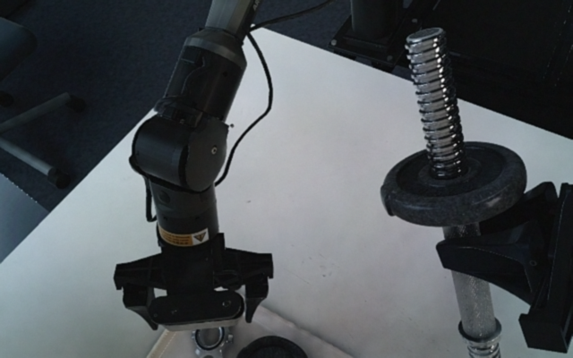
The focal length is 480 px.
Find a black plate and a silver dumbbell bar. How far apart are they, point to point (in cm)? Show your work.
Black plate: at (410, 196), depth ≈ 31.2 cm
Silver dumbbell bar: at (453, 164), depth ≈ 31.2 cm
Offset across the image ≈ 3.5 cm
Depth offset = 31.2 - 31.2 = 0.0 cm
Straight-line distance = √(offset across the image² + depth offset²) = √(3.5² + 0.0²) = 3.5 cm
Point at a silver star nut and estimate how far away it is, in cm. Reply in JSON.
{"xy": [224, 333], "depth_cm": 58.1}
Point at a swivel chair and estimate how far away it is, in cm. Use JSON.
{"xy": [53, 175], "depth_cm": 170.6}
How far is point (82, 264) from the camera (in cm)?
69.5
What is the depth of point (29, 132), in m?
1.93
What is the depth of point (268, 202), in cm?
69.5
